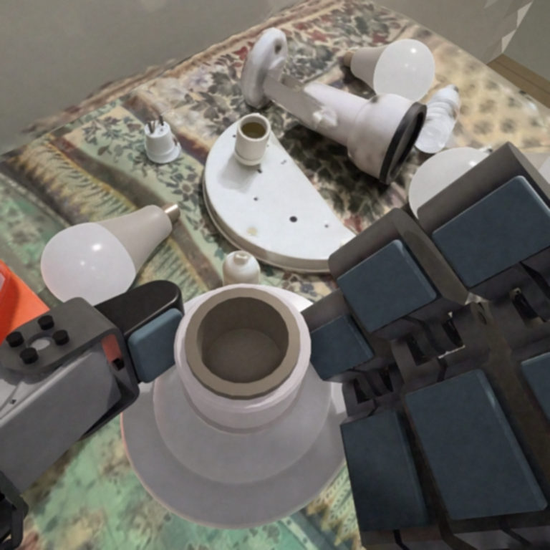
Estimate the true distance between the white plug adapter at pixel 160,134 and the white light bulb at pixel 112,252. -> Approx. 197 mm
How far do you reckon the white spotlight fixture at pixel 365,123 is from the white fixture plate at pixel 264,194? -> Approx. 147 mm
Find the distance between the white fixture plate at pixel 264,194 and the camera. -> Approx. 486 mm
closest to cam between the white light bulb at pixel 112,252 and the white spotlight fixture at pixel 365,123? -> The white light bulb
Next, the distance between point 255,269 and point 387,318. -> Approx. 293 mm
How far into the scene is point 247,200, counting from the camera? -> Approx. 480 mm
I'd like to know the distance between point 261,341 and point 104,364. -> Approx. 51 mm
